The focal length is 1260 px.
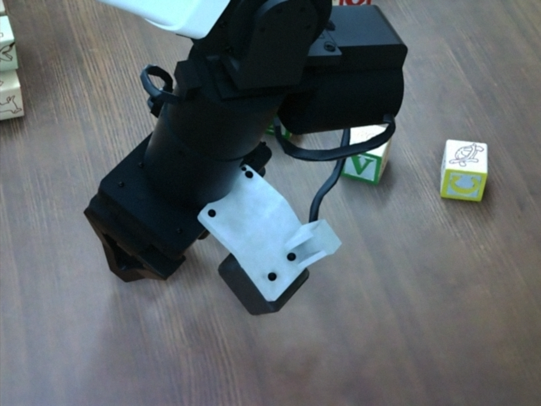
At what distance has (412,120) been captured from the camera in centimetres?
96.0

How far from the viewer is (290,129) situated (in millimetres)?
729

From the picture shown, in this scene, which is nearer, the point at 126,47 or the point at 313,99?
the point at 313,99

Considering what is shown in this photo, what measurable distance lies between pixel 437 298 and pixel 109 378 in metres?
0.224

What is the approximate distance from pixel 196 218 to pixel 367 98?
4.98 inches

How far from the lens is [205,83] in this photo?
2.208 feet

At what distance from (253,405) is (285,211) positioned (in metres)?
0.122

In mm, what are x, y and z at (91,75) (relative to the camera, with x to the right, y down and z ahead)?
(-139, -99, 981)

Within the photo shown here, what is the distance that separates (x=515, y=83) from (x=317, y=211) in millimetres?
287

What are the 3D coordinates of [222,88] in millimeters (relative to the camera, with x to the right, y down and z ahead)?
(-25, -61, 670)

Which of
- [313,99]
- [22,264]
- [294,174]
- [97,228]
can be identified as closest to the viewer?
[313,99]

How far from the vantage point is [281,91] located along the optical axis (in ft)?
2.238

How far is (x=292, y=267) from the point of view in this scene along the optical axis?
76.8 cm

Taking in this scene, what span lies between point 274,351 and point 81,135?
24.0 cm

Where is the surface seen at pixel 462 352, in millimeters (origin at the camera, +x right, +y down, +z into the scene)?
(123, 96, 813)

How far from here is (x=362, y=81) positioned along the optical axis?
2.325ft

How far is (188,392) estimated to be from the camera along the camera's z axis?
30.86 inches

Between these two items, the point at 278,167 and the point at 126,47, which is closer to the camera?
the point at 278,167

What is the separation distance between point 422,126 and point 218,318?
9.46 inches

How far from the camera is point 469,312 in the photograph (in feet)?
2.742

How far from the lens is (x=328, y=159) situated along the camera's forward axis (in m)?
0.741

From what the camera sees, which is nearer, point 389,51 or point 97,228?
point 389,51

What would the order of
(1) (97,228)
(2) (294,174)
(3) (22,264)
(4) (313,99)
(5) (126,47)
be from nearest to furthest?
(4) (313,99), (1) (97,228), (3) (22,264), (2) (294,174), (5) (126,47)
